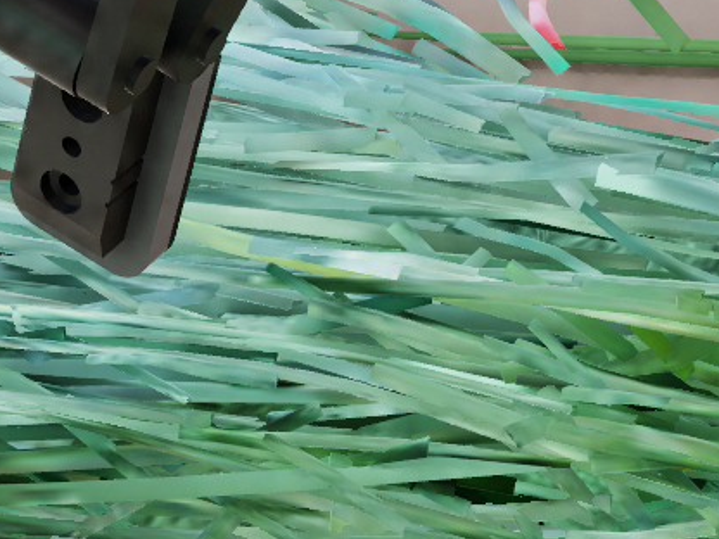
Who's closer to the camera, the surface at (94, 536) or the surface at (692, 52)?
the surface at (94, 536)
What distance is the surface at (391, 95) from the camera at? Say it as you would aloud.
nine hundred eighty-six millimetres
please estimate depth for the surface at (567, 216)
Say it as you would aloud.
nine hundred forty-six millimetres
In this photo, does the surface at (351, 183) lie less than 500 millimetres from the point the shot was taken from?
no
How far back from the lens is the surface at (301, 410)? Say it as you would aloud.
nine hundred twenty-one millimetres
